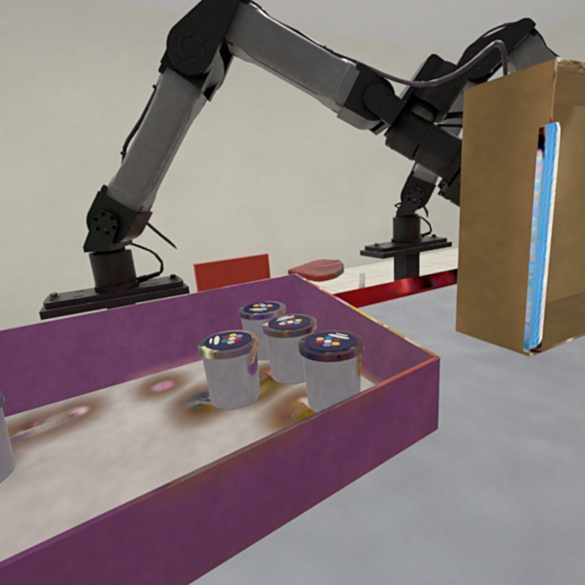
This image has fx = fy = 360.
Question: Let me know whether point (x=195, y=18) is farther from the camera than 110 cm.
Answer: Nope.

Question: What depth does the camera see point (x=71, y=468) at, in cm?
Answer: Around 22.8 cm.

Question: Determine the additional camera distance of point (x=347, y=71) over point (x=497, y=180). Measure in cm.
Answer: Around 16.4 cm.

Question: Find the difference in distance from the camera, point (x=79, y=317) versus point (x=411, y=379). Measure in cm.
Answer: Around 9.4 cm.

